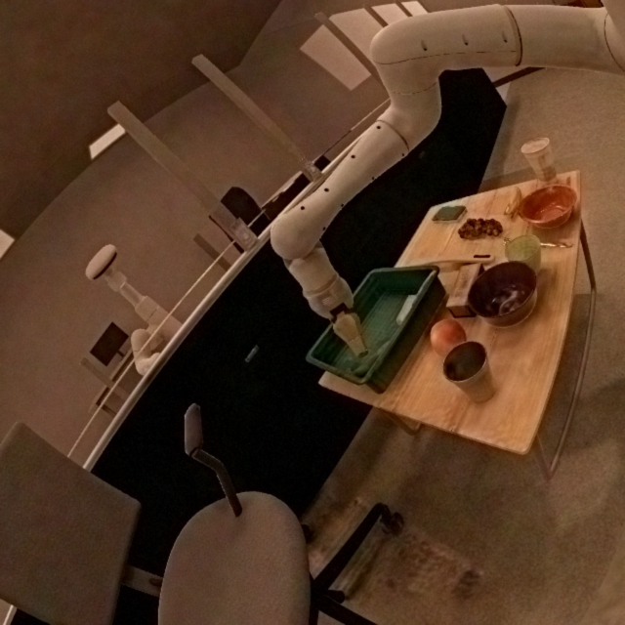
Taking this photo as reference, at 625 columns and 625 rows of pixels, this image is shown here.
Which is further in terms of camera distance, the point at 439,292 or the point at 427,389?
the point at 439,292

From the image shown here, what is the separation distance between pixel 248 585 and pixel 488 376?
21.31 inches

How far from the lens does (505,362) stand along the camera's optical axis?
47.9 cm

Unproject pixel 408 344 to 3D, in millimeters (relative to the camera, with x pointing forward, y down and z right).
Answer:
(662, 69, 210)

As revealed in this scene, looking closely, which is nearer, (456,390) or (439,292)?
(456,390)

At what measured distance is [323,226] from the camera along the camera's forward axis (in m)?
0.528

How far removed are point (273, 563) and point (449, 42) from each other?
86.8 centimetres

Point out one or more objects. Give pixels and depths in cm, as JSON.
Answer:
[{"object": "grey metal cup", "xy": [473, 366], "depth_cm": 48.5}, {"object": "office chair", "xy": [82, 578], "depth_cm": 36.8}, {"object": "dark purple bowl", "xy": [504, 296], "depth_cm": 56.5}, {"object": "green cup", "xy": [530, 253], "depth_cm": 56.1}, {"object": "dish brush", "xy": [427, 262], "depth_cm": 81.5}]

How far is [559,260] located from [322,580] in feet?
3.294

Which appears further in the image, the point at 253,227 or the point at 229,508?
the point at 253,227

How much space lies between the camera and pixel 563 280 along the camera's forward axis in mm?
475

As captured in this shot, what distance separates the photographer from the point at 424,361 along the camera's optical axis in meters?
0.630

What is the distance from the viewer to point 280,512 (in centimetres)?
50.1

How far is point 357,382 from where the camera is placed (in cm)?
61.5

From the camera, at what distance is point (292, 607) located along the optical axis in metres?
0.328

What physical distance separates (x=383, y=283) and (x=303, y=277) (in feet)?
1.309

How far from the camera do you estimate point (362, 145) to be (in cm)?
50.2

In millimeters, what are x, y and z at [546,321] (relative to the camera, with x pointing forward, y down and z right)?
(460, 17, 424)
